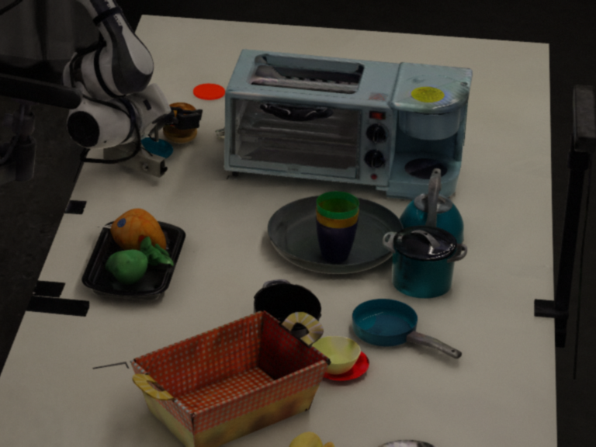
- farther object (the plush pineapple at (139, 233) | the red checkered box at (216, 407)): The plush pineapple
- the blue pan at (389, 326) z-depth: 11 feet
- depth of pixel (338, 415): 11 feet
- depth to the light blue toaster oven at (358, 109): 12 feet
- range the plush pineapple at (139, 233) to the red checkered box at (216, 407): 2 feet
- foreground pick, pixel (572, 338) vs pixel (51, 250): Pixel (51, 250)
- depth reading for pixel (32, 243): 17 feet
